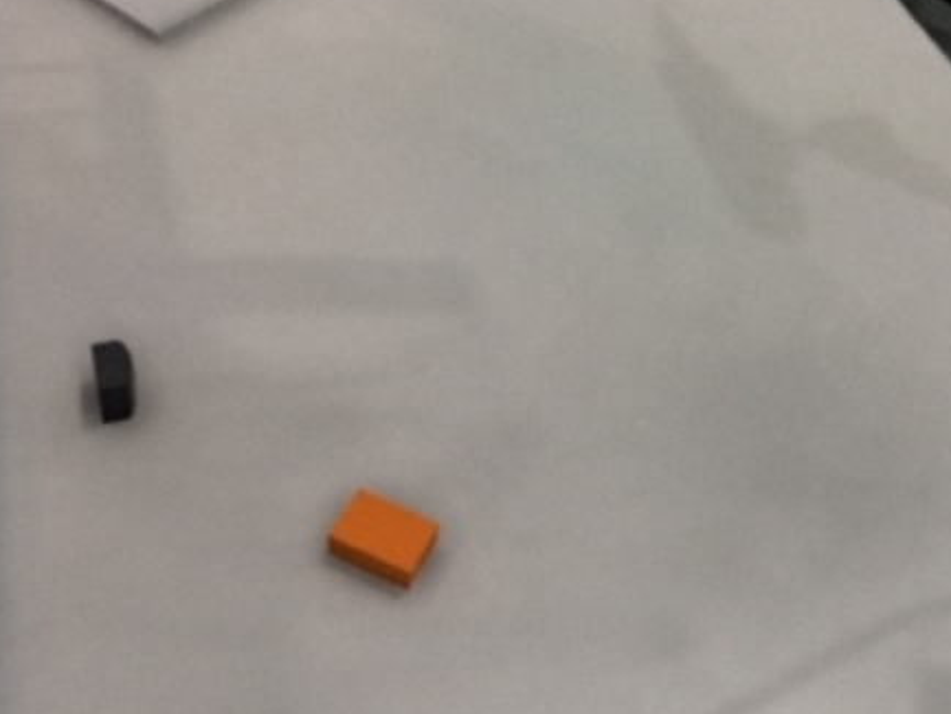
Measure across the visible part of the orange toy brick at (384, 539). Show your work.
True size: about 2.5 cm
Endpoints: (338, 518), (425, 558)
Size in pixels = sqrt((425 - 338)^2 + (558 - 518)^2) = 96 px
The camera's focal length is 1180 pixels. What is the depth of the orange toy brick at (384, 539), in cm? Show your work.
Distance = focal length * true size / size in pixels = 1180 * 2.5 / 96 = 30.7 cm
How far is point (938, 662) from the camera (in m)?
0.326
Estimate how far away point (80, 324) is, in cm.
34.9
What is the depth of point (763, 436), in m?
0.371
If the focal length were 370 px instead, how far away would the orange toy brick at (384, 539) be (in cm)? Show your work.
Distance = focal length * true size / size in pixels = 370 * 2.5 / 96 = 9.6 cm
